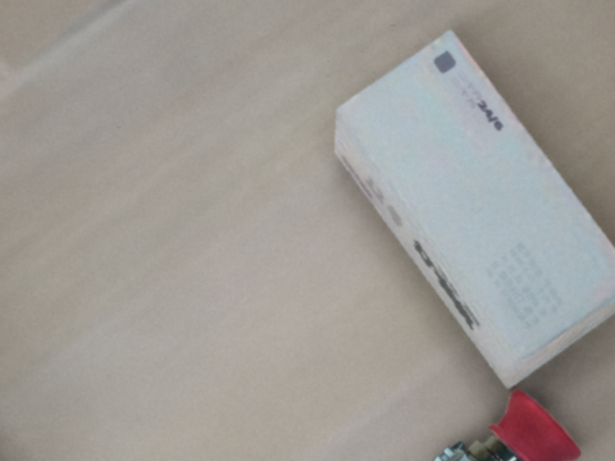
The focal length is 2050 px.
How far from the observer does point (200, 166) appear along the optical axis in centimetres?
87.8

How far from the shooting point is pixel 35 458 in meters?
0.846

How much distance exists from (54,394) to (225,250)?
0.094 m

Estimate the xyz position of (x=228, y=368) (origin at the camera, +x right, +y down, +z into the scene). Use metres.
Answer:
(-0.033, 0.057, 0.855)

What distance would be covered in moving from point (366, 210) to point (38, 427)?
165 millimetres

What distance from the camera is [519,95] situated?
886mm

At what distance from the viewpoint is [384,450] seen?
2.776ft

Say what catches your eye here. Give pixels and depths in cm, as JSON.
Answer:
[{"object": "white box", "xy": [527, 305], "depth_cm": 80.2}, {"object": "red emergency stop button", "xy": [540, 433], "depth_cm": 81.3}]

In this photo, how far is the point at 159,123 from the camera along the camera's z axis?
883 mm

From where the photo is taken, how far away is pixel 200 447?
847 millimetres

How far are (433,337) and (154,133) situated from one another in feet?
0.487

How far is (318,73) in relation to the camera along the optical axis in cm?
88.9

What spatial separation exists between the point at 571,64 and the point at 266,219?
0.489 feet

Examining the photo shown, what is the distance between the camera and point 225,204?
874 millimetres

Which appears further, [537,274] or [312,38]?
[312,38]

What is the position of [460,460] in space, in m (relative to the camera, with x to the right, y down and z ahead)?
(0.061, 0.091, 0.817)

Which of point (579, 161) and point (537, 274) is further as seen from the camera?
point (579, 161)
